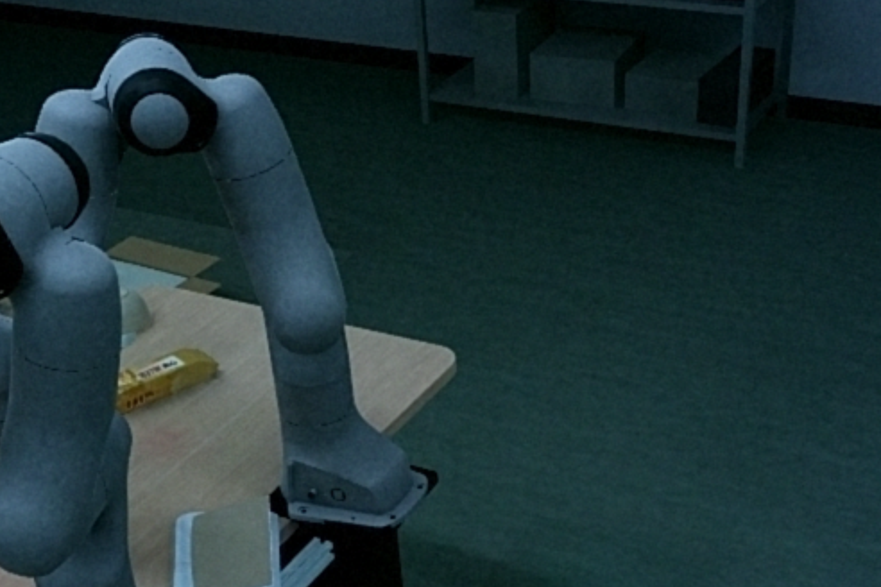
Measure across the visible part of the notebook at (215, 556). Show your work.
True size ≈ 15.1 cm
Opposite edges: (172, 561), (279, 550)
Apparent size = √((279 − 172)² + (561 − 550)²) = 108 px
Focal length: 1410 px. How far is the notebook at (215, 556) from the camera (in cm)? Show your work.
Depth = focal length × true size / apparent size = 1410 × 15.1 / 108 = 197.1 cm
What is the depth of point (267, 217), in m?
1.787
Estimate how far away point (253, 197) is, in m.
1.771
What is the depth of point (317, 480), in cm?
201.9
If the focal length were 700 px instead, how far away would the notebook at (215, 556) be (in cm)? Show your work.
Depth = focal length × true size / apparent size = 700 × 15.1 / 108 = 97.9 cm
